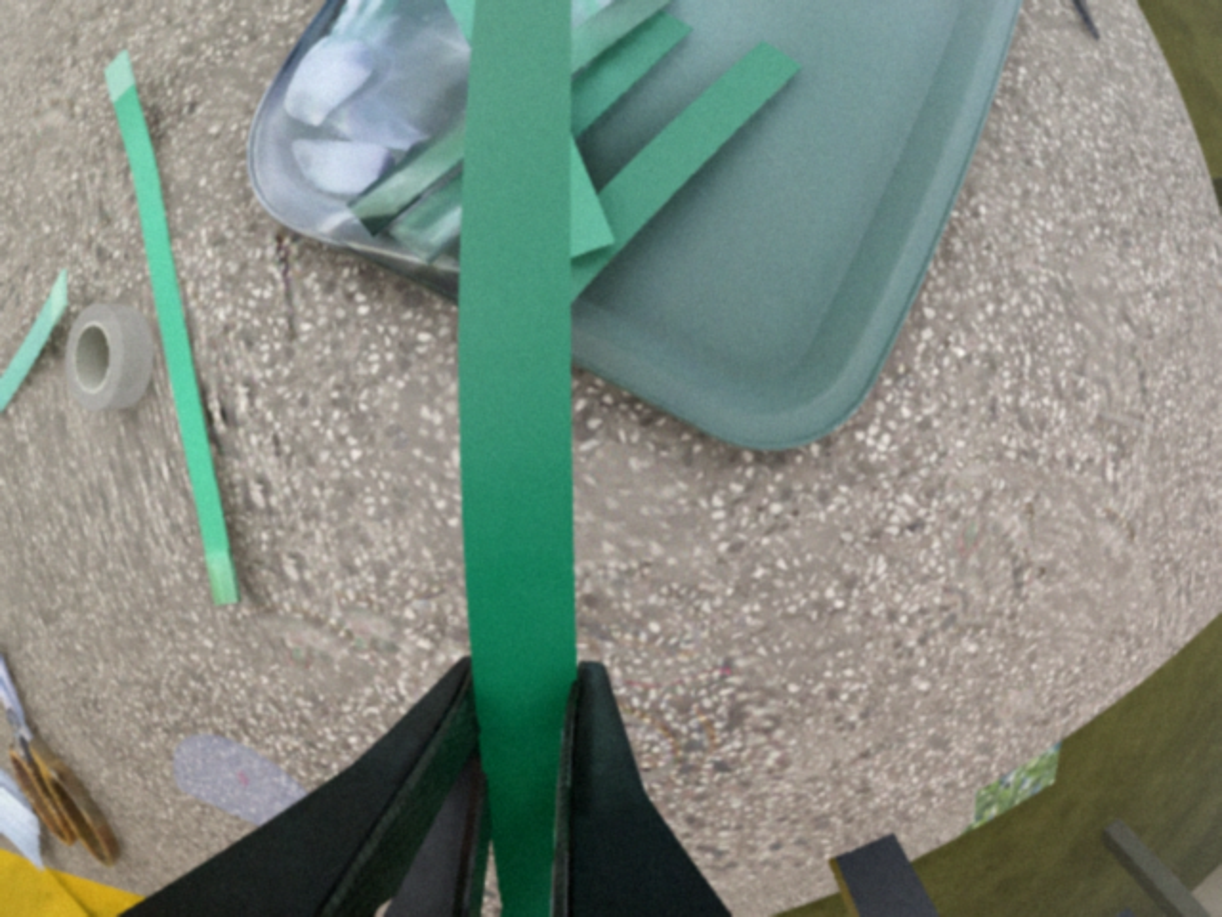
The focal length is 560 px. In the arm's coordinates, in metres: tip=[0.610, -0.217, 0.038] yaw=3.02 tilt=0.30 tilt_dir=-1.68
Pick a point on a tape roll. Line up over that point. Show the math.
Tape roll: at (128, 348)
Going straight down, the gripper lands at: (566, 540)
Error right in the image ≈ -0.159 m
Error up in the image ≈ 0.068 m
Image right, in the arm's axes = (cos(yaw), sin(yaw)) = (cos(3.02), sin(3.02)) = (-0.993, 0.121)
Image up, in the arm's axes = (-sin(yaw), cos(yaw)) = (-0.121, -0.993)
Move = error right * image right + error up * image up = -0.159 * (-0.993, 0.121) + 0.068 * (-0.121, -0.993) = (0.150, -0.087) m
Goal = tip + move = (0.610, -0.217) + (0.150, -0.087) = (0.760, -0.304) m
Length of the move = sqrt(0.150^2 + (-0.087)^2) = 0.173 m
Lined up before the move (within 0.02 m)? 0.173 >= 0.02, so no
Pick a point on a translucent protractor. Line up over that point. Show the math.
Translucent protractor: at (262, 791)
Going straight down, the gripper lands at: (566, 540)
Error right in the image ≈ -0.145 m
Error up in the image ≈ -0.130 m
Image right, in the arm's axes = (cos(yaw), sin(yaw)) = (cos(3.02), sin(3.02)) = (-0.993, 0.121)
Image up, in the arm's axes = (-sin(yaw), cos(yaw)) = (-0.121, -0.993)
Move = error right * image right + error up * image up = -0.145 * (-0.993, 0.121) + (-0.130) * (-0.121, -0.993) = (0.160, 0.112) m
Goal = tip + move = (0.610, -0.217) + (0.160, 0.112) = (0.770, -0.105) m
Length of the move = sqrt(0.160^2 + 0.112^2) = 0.195 m
Lined up before the move (within 0.02 m)? 0.195 >= 0.02, so no
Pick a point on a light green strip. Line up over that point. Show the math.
Light green strip: at (146, 182)
Going straight down, the gripper lands at: (566, 540)
Error right in the image ≈ -0.169 m
Error up in the image ≈ 0.136 m
Image right, in the arm's axes = (cos(yaw), sin(yaw)) = (cos(3.02), sin(3.02)) = (-0.993, 0.121)
Image up, in the arm's axes = (-sin(yaw), cos(yaw)) = (-0.121, -0.993)
Move = error right * image right + error up * image up = -0.169 * (-0.993, 0.121) + 0.136 * (-0.121, -0.993) = (0.151, -0.155) m
Goal = tip + move = (0.610, -0.217) + (0.151, -0.155) = (0.761, -0.372) m
Length of the move = sqrt(0.151^2 + (-0.155)^2) = 0.216 m
Lined up before the move (within 0.02 m)? 0.216 >= 0.02, so no
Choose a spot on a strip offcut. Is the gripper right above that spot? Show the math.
Strip offcut: at (401, 188)
Going straight down, the gripper lands at: (566, 540)
Error right in the image ≈ -0.045 m
Error up in the image ≈ 0.106 m
Image right, in the arm's axes = (cos(yaw), sin(yaw)) = (cos(3.02), sin(3.02)) = (-0.993, 0.121)
Image up, in the arm's axes = (-sin(yaw), cos(yaw)) = (-0.121, -0.993)
Move = error right * image right + error up * image up = -0.045 * (-0.993, 0.121) + 0.106 * (-0.121, -0.993) = (0.032, -0.111) m
Goal = tip + move = (0.610, -0.217) + (0.032, -0.111) = (0.642, -0.328) m
Length of the move = sqrt(0.032^2 + (-0.111)^2) = 0.116 m
Lined up (within 0.02 m)? 0.116 >= 0.02, so no
